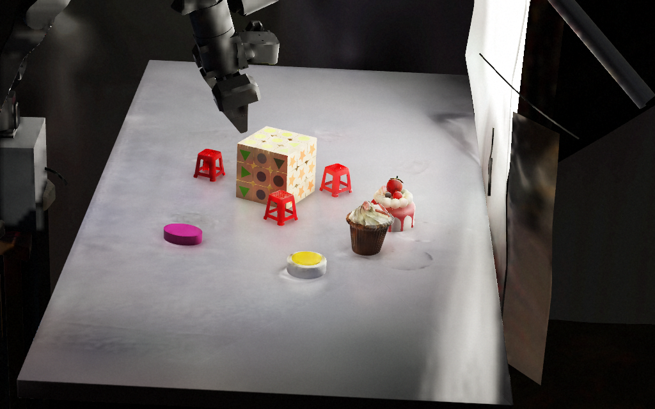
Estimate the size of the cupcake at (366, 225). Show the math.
Real size ≈ 7.8 cm
Edge pixels: (354, 252), (377, 202)
Size in the image = √((377 - 354)² + (252 - 202)²) = 55 px
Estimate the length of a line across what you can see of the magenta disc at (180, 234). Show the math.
Real size ≈ 5.6 cm
Edge pixels: (163, 234), (202, 234)
Size in the image = 202 - 163 = 39 px
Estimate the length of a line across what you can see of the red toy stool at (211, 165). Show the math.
Real size ≈ 4.5 cm
Edge pixels: (196, 162), (223, 168)
Size in the image = √((223 - 196)² + (168 - 162)²) = 28 px
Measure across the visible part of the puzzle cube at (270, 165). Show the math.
Real size ≈ 12.2 cm
Edge pixels: (236, 164), (315, 167)
Size in the image = √((315 - 236)² + (167 - 164)²) = 79 px
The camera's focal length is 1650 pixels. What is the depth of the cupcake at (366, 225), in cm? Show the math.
Depth = focal length · real size / size in the image = 1650 · 7.8 / 55 = 234.0 cm
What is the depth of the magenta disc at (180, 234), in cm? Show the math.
Depth = focal length · real size / size in the image = 1650 · 5.6 / 39 = 236.9 cm
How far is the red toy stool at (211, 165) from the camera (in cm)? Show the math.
Depth = focal length · real size / size in the image = 1650 · 4.5 / 28 = 265.2 cm
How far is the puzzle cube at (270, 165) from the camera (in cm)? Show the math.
Depth = focal length · real size / size in the image = 1650 · 12.2 / 79 = 254.8 cm
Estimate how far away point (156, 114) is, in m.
2.80
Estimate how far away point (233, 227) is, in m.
2.39
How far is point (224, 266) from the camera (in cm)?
227.0
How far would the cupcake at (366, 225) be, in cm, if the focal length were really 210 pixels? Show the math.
Depth = focal length · real size / size in the image = 210 · 7.8 / 55 = 29.8 cm
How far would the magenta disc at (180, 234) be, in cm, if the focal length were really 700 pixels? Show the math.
Depth = focal length · real size / size in the image = 700 · 5.6 / 39 = 100.5 cm
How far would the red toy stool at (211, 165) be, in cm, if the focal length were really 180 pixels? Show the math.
Depth = focal length · real size / size in the image = 180 · 4.5 / 28 = 28.9 cm
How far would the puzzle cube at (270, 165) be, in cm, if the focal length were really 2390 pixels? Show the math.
Depth = focal length · real size / size in the image = 2390 · 12.2 / 79 = 369.1 cm
